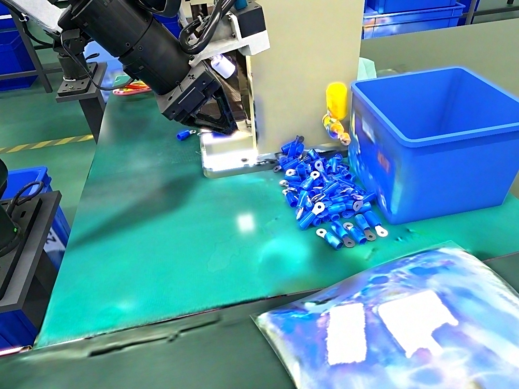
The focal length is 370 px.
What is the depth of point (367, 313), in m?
0.372
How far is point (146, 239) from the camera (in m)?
0.524
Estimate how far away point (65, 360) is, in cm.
39.4
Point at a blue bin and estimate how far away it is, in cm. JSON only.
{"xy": [410, 144], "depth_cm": 42.3}
